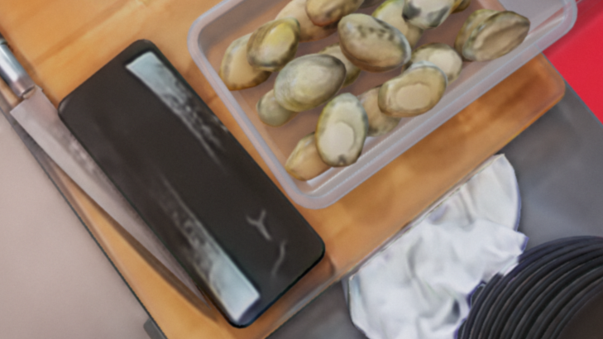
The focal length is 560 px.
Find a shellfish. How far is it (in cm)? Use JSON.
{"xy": [378, 44], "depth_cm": 42.5}
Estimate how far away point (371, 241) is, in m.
0.449
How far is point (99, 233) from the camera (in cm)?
44.2
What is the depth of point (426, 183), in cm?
45.7
